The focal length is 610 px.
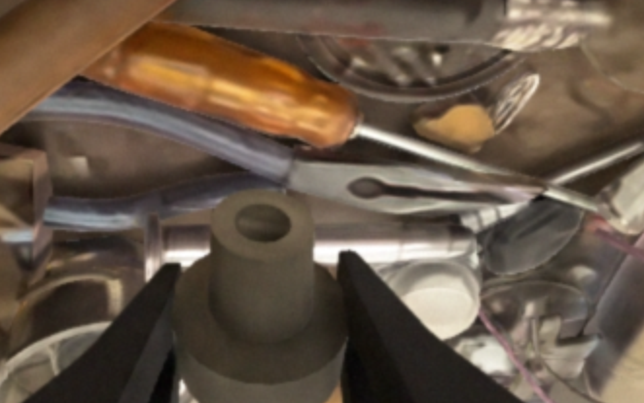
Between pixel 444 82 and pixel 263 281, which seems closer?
pixel 263 281

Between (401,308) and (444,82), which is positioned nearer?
(401,308)

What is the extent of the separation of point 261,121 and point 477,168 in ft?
0.276

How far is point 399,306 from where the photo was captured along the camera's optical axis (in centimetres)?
9.0

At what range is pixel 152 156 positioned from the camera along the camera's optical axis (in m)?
0.217

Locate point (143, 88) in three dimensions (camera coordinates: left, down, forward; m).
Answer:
(0.054, -0.034, 0.175)

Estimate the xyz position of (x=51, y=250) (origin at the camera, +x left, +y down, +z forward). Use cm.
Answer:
(10.7, 1.8, 23.5)

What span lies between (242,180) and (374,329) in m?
0.138

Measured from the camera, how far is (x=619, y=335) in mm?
271

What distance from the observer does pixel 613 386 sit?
28.1 centimetres

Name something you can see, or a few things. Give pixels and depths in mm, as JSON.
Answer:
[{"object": "utensil", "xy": [613, 16], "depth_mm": 174}, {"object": "dark grey stepped cylinder", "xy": [279, 308], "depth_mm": 93}]

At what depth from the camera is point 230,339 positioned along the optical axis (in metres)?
0.098

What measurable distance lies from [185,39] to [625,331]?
0.700 ft

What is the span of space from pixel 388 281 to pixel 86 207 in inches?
4.80

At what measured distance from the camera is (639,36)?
177mm

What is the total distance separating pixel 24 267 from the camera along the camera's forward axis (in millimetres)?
209

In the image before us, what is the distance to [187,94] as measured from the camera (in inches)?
7.03
